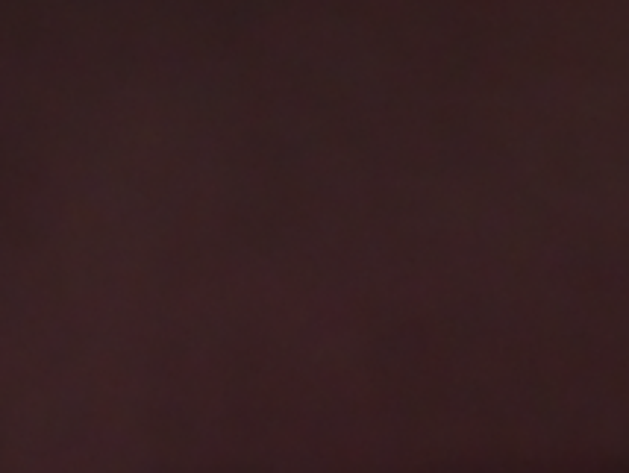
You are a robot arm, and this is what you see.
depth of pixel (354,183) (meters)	0.239
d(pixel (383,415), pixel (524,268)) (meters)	0.030
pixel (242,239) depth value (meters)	0.239
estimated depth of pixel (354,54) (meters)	0.244
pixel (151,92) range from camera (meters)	0.246
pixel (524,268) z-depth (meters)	0.233
